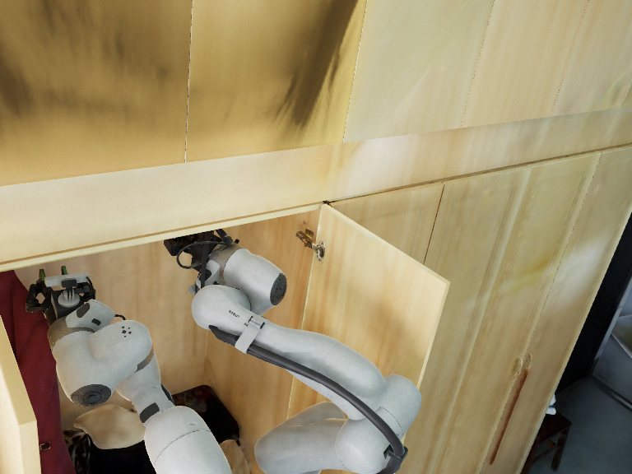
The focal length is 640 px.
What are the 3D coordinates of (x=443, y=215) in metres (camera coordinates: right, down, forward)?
(0.374, -0.064, 1.860)

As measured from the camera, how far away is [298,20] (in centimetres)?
126.1

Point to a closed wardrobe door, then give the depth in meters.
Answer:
[509, 309], 2.410 meters

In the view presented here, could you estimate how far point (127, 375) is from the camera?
120.8cm

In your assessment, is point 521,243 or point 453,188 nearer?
point 453,188

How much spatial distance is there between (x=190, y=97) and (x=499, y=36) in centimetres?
87.6

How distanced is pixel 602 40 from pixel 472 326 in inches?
40.64

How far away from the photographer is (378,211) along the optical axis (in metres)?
1.681

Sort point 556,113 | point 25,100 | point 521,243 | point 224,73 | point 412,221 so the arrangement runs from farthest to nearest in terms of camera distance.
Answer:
1. point 521,243
2. point 556,113
3. point 412,221
4. point 224,73
5. point 25,100

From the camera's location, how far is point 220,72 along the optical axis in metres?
1.214

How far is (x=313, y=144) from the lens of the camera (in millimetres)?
1438

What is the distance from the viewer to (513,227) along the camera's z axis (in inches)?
84.22

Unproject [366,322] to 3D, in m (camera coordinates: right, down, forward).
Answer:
(0.122, 0.207, 1.533)

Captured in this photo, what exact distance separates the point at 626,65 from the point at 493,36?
726 mm

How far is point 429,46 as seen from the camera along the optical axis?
59.43 inches

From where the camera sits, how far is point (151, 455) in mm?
1066

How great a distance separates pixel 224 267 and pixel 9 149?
0.508 meters

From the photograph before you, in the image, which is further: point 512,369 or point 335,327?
point 512,369
